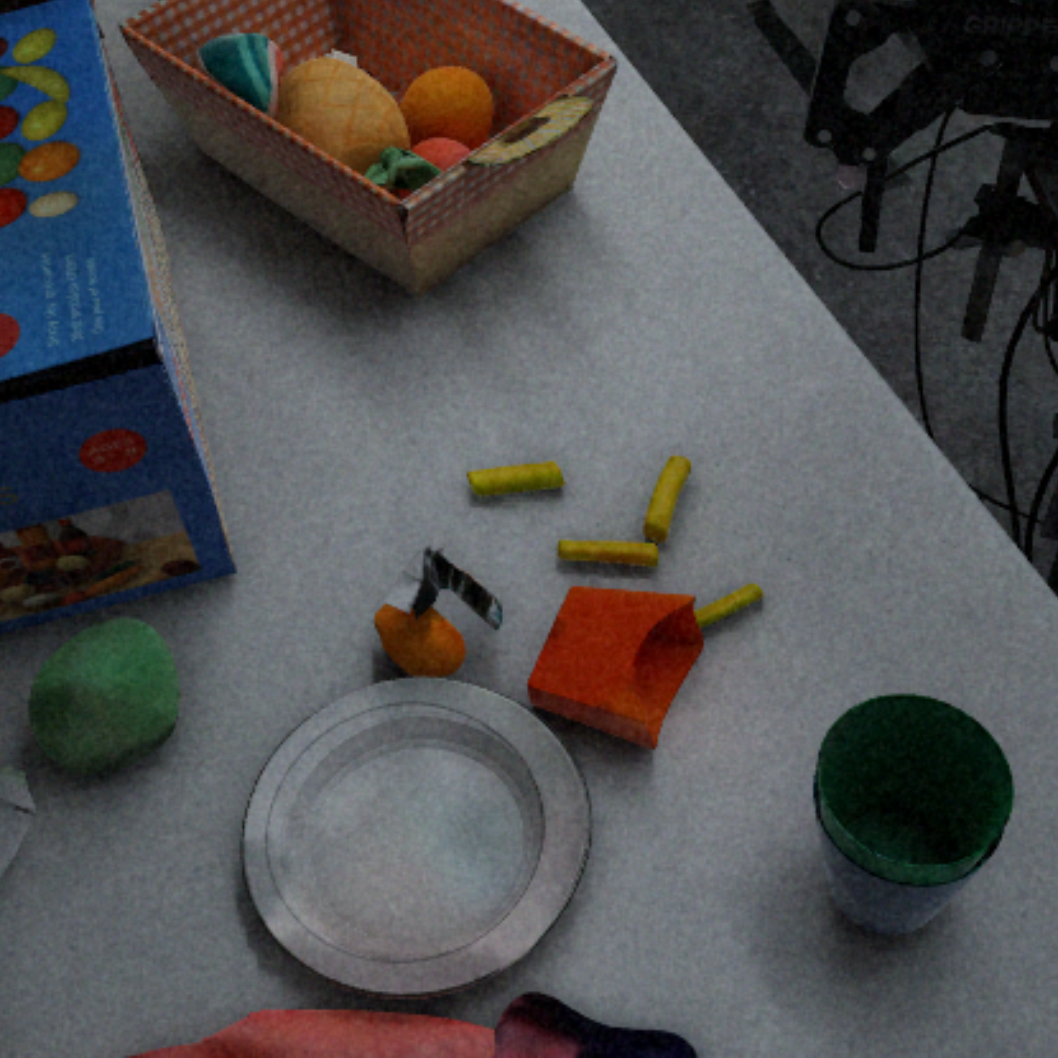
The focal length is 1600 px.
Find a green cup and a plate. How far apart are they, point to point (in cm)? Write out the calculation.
Green cup: pixel (911, 827), depth ~ 72.3 cm
Plate: pixel (378, 901), depth ~ 72.5 cm
Gap in the image plane ~ 24.3 cm
Depth gap = 72.5 - 72.3 = 0.2 cm
Straight-line distance = sqrt(gap in the image plane**2 + depth gap**2) = sqrt(24.3**2 + 0.2**2) = 24.3 cm
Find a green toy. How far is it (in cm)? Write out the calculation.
Location: (72, 697)
Opposite edges: (33, 734), (175, 663)
Apparent span = sqrt((175 - 33)**2 + (734 - 663)**2) = 159 px
True span ~ 7.3 cm
Distance from the camera = focal length * true span / apparent span = 1600 * 7.3 / 159 = 73.5 cm
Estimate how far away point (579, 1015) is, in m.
0.68
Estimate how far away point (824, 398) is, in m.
0.92
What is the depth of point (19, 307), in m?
0.73
